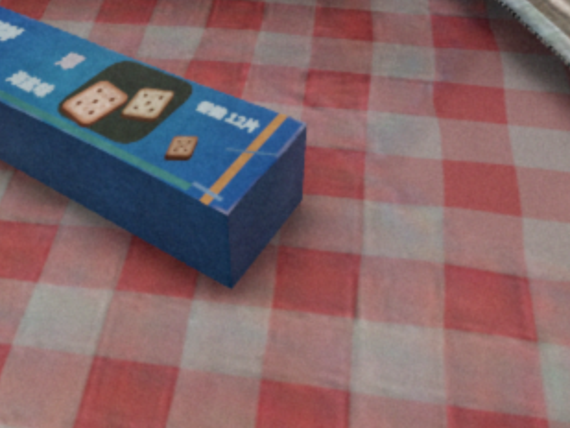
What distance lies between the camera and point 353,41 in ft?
1.394

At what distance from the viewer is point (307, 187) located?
0.350 metres

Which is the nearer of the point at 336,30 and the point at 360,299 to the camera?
the point at 360,299

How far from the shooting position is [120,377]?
28.3cm

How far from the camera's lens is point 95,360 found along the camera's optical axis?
287 mm

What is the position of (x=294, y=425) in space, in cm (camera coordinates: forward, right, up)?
(27.3, 0.3, -7.0)

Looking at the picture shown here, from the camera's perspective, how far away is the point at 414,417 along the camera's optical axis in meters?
0.277

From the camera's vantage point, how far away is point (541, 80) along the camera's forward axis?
40.3cm

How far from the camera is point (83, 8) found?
44.7 cm

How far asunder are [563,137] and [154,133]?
0.185 m

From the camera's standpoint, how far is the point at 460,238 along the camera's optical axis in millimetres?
332

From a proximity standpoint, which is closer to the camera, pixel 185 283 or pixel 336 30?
pixel 185 283

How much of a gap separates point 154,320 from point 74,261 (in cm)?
4.5

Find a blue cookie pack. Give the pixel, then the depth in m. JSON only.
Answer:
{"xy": [13, 95], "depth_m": 0.320}

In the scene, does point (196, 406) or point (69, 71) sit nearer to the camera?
point (196, 406)

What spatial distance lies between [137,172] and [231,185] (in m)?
0.036

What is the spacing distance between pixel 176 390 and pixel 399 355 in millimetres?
79

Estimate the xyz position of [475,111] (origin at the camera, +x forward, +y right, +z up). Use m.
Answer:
(0.386, 0.087, 0.047)
